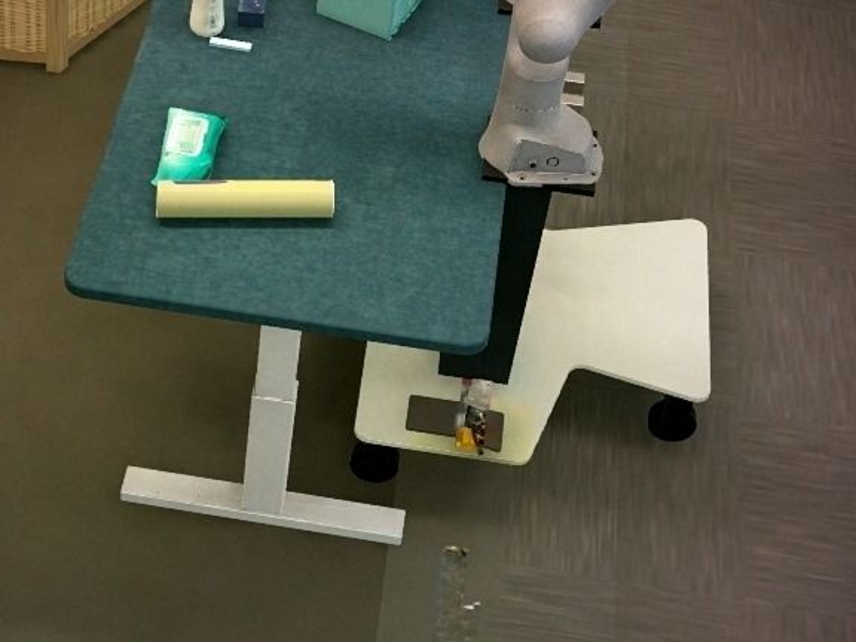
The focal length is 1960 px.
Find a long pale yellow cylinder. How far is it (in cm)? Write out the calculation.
Location: (238, 195)
Edge pixels: (156, 198), (332, 198)
Size in the image = 332 - 156 = 176 px
Actual size: about 30.1 cm
Depth = focal length * actual size / size in the image = 1960 * 30.1 / 176 = 335.2 cm
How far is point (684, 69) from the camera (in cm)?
498.2
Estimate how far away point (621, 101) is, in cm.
487.1
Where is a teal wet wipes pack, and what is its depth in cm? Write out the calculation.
Location: (199, 143)
Edge pixels: (163, 144), (213, 156)
Size in the image = sqrt((213 - 163)^2 + (156 - 144)^2) = 51 px
Actual size: about 9.0 cm
Depth = focal length * actual size / size in the image = 1960 * 9.0 / 51 = 345.9 cm
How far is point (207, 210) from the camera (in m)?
3.34
